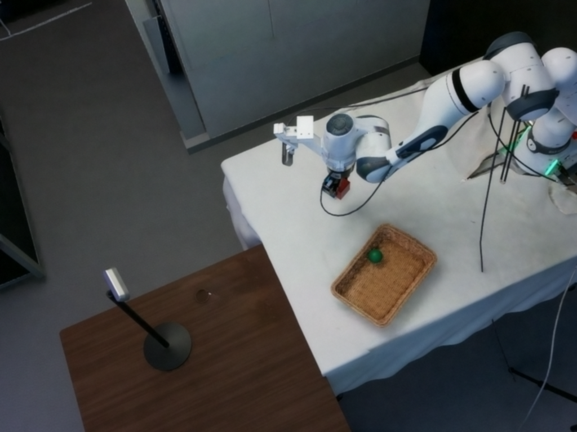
Input: From the camera, how far is the brown wicker basket seen at (x=358, y=291)?
Output: 1.81 metres.
Input: From the camera, how far is pixel (x=423, y=205)?
Output: 1.92 metres.
Input: From the camera, how far is pixel (x=339, y=43)?
Output: 2.73 metres.
Input: From the camera, how far is pixel (x=117, y=229)?
Output: 2.81 metres.
Input: From the camera, how far is pixel (x=571, y=112)?
Output: 1.57 metres.
Input: From the camera, how far is pixel (x=6, y=167)?
Output: 2.80 metres.
